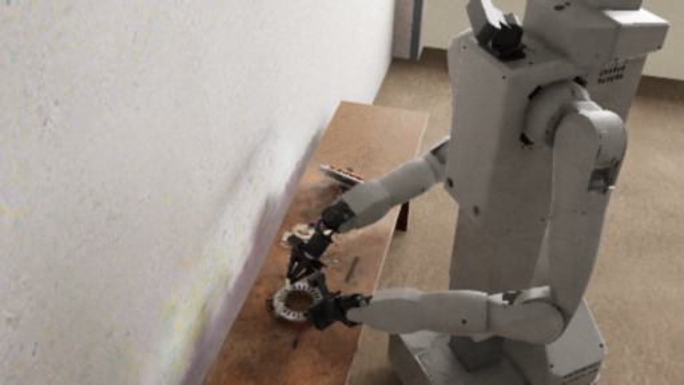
Say the depth of the stator core seen at (298, 321). In centimetres, please. A rough figure will do. Digits only.
Answer: 185
Estimate how far from the lens the point at (605, 238) is. In centimetres, please. A rough figure will do. Digits only.
Answer: 294
I want to know how far the point at (80, 34) is from the stator core seen at (298, 321). In centimetres, please. A rough figure will do. Digits only.
Answer: 101
Give me the depth of the point at (80, 34). In centimetres, please. A rough figure will do. Digits only.
Answer: 111
